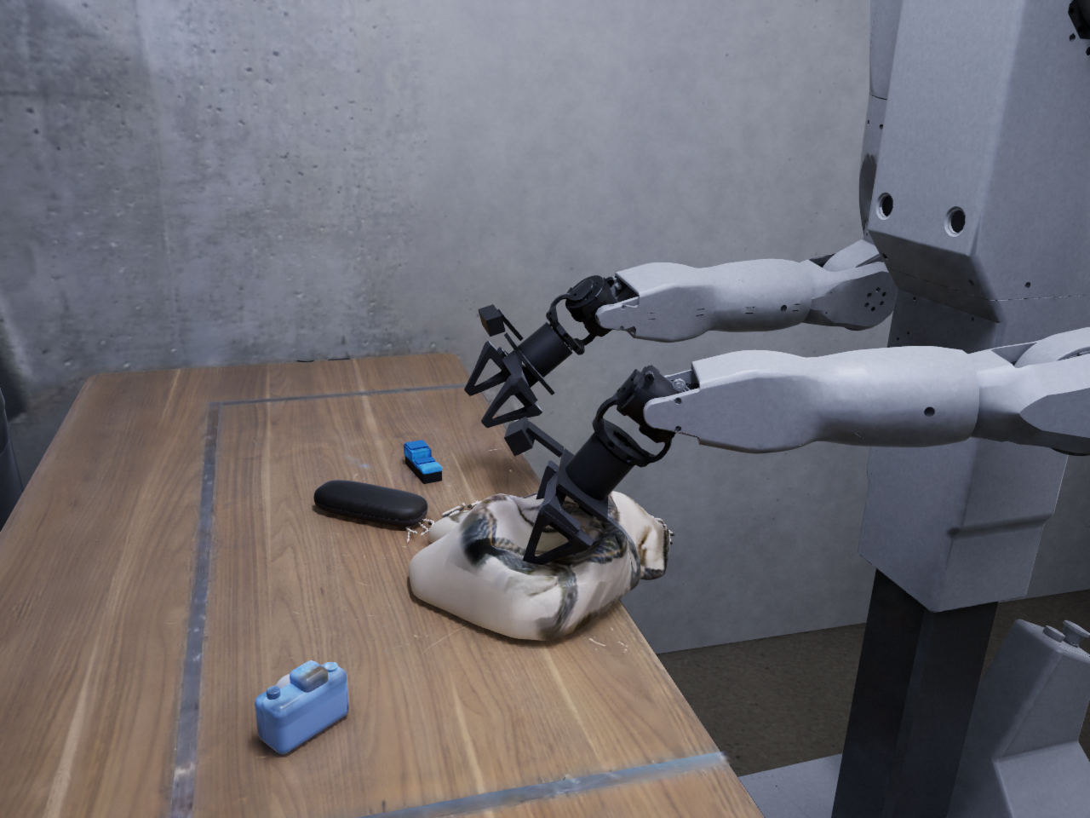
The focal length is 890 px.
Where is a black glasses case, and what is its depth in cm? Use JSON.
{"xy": [349, 504], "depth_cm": 118.9}
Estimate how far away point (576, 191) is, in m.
1.887
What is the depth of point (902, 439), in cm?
90.2
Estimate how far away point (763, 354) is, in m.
0.943
